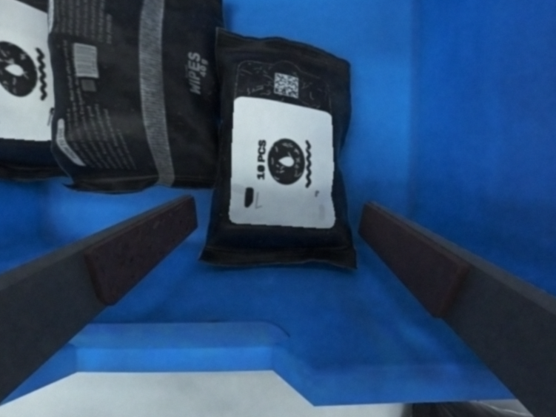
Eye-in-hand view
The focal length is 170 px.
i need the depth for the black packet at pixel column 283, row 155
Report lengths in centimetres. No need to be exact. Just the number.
9
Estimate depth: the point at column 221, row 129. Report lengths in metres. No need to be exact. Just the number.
0.10
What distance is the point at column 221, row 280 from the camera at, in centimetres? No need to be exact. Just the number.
9
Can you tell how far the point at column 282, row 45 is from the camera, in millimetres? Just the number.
98
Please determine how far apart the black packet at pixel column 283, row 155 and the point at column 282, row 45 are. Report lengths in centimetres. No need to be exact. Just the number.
7
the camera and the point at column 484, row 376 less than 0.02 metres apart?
nope
